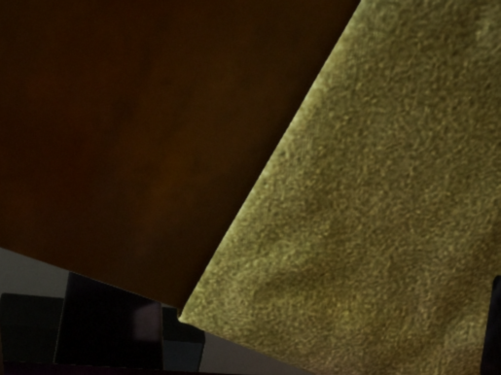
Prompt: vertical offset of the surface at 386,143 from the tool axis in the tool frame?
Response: down by 20mm

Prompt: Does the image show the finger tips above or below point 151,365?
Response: above

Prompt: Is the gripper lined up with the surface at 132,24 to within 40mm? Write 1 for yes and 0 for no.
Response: 0

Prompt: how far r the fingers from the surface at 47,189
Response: about 239mm

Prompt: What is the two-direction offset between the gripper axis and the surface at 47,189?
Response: left by 84mm, then down by 45mm

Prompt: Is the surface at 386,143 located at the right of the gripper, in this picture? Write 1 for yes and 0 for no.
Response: 1

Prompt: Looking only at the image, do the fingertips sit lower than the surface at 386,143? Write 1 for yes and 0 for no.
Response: 1

